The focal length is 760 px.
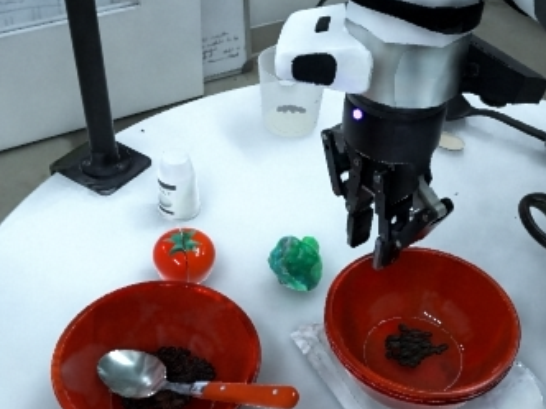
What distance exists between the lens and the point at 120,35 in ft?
6.654

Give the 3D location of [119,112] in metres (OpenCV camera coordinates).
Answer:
(-0.427, -0.255, 2.168)

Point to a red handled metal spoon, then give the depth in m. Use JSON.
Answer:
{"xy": [137, 372], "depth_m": 0.637}

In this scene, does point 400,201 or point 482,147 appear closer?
point 400,201

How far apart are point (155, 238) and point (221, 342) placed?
6.69 inches

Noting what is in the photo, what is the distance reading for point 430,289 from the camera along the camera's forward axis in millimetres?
689

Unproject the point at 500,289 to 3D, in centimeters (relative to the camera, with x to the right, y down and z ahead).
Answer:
(19.6, 7.3, 64.4)

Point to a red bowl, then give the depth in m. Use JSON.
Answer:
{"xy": [365, 293], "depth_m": 0.679}

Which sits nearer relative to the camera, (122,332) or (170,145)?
(122,332)

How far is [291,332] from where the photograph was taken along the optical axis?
2.278 feet

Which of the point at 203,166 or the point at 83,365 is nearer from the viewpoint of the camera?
the point at 83,365

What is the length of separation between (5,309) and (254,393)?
27.9 centimetres

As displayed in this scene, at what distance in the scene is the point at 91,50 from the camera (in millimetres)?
754

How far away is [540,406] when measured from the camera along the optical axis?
0.610m

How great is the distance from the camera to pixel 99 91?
0.786m

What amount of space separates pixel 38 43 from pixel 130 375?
1471mm

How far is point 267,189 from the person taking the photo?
0.845m

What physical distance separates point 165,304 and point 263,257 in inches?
5.39

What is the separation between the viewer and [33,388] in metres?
0.643
